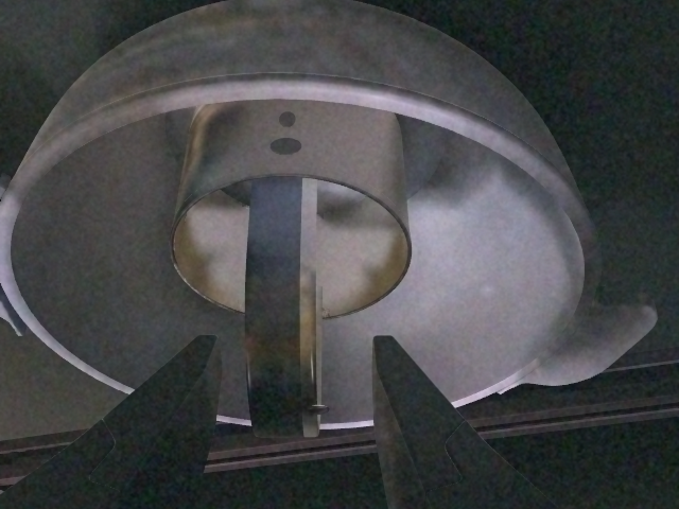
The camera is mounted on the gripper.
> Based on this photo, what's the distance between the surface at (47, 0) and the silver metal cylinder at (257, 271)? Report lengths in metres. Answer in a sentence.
A straight line from the surface at (47, 0) to the silver metal cylinder at (257, 271) would be 0.078 m long.
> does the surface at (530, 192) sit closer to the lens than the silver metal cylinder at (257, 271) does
no
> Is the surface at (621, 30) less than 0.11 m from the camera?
no
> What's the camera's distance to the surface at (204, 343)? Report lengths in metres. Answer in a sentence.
In this image, the depth of the surface at (204, 343) is roughly 0.145 m.
